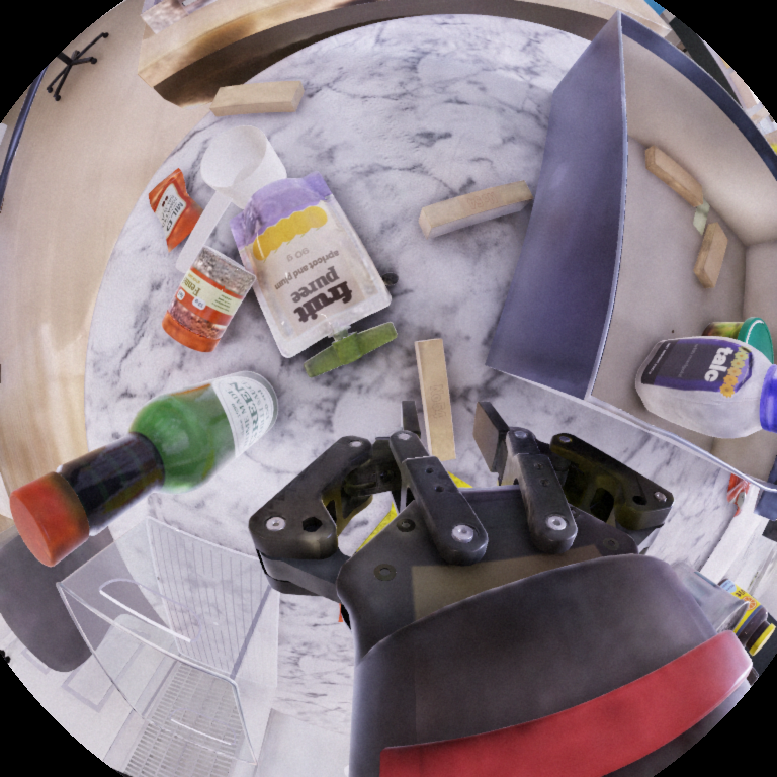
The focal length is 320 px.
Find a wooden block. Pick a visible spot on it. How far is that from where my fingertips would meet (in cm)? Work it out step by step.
Where the fingertips would meet: pixel (444, 417), depth ≈ 17.0 cm
Wooden block: pixel (431, 377), depth ≈ 18.9 cm
Ahead = object depth - fingertip depth = 18.9 - 17.0 = 1.9 cm
Right of the fingertips ≈ -0.4 cm
Down from the fingertips ≈ -2.1 cm
Total distance = √(ahead² + right² + down²) = √(1.9² + (-0.4)² + (-2.1)²) = 2.9 cm
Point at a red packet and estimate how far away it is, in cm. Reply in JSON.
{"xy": [177, 209], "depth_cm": 18.4}
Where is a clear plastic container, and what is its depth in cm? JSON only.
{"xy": [132, 598], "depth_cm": 19.4}
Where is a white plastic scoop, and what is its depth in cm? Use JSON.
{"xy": [235, 161], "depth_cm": 17.6}
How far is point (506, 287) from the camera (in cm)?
20.6
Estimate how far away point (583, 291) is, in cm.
11.1
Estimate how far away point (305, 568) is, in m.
0.072
